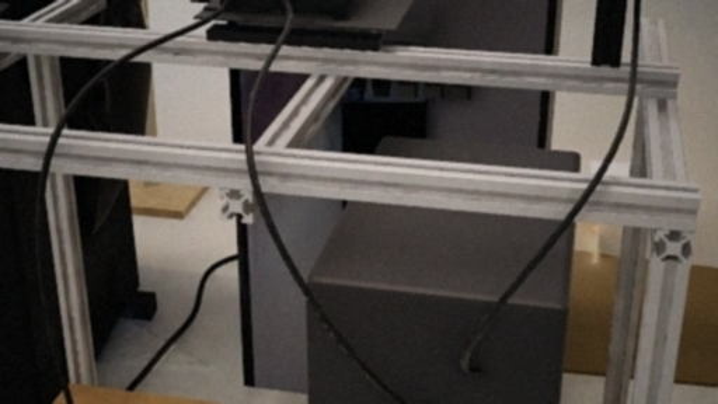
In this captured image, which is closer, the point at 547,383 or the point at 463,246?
the point at 547,383

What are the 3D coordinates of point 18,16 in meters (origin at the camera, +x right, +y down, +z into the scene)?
(-0.345, -0.189, 1.099)

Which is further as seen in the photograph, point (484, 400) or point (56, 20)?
point (56, 20)

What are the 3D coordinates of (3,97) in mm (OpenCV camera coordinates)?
(-358, -105, 1091)

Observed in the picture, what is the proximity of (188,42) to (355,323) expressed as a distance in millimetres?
271

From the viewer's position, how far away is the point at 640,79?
0.752m

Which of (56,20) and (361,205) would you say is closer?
(361,205)

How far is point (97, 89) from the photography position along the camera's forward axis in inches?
50.53

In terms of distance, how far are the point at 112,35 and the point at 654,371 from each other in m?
0.466

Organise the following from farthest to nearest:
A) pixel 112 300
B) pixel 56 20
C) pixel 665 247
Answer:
1. pixel 112 300
2. pixel 56 20
3. pixel 665 247

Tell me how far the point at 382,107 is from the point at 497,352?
21.82 inches

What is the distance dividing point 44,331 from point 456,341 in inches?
28.07

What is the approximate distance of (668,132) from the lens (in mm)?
706

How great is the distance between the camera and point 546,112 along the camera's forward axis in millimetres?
1143

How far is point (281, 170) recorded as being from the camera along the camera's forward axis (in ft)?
1.958

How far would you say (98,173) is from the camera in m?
0.623

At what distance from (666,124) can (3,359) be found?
804mm

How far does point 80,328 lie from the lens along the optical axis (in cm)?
105.6

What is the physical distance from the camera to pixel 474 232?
0.718 m

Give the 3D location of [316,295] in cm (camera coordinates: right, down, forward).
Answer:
(-2.6, 5.7, 66.1)

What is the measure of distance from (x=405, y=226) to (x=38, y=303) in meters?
0.628

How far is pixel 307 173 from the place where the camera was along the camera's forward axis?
1.949ft

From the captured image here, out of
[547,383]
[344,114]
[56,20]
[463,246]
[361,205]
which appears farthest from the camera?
[344,114]
